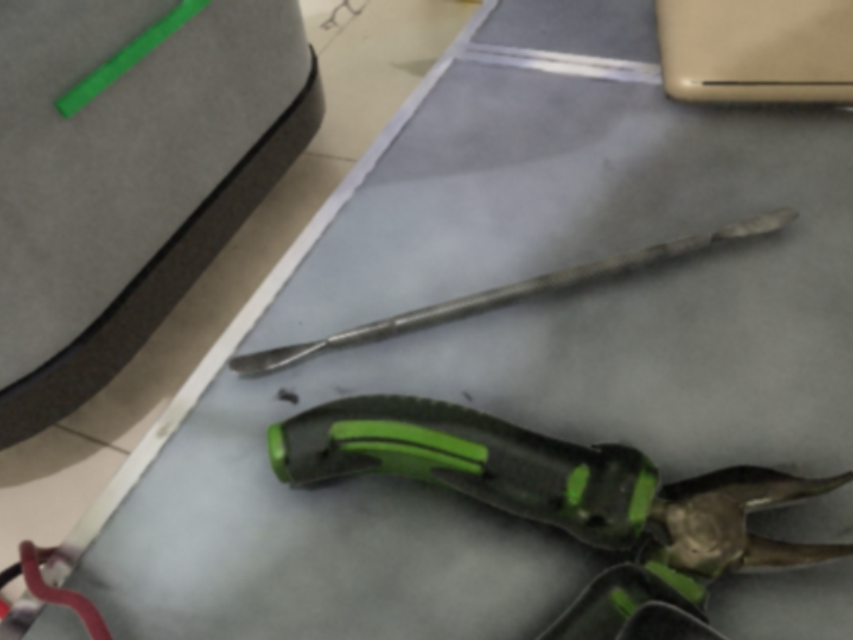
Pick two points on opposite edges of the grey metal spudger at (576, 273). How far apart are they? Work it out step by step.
Actual size ≈ 16.3 cm
Endpoints: (229, 369), (799, 213)
Apparent size = √((799 − 229)² + (369 − 213)²) = 591 px
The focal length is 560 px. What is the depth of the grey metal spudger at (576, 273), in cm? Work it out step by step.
Depth = focal length × actual size ÷ apparent size = 560 × 16.3 ÷ 591 = 15.4 cm
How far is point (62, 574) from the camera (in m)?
0.124
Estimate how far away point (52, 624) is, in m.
0.119
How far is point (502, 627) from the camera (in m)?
0.109
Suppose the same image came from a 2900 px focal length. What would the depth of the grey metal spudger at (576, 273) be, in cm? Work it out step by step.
Depth = focal length × actual size ÷ apparent size = 2900 × 16.3 ÷ 591 = 80.0 cm
